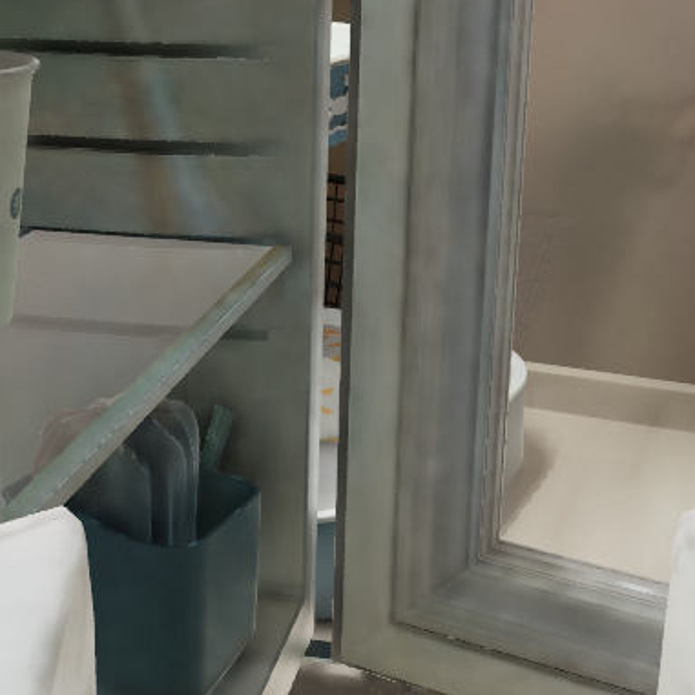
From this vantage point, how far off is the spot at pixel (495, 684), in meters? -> 0.609 meters.
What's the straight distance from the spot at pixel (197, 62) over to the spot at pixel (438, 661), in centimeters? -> 26.7 centimeters.
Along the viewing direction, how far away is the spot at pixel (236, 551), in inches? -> 21.7 inches.
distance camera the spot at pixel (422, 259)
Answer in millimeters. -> 574 millimeters.
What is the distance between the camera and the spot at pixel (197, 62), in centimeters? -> 57.1 centimeters.
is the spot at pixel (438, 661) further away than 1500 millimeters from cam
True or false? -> False.
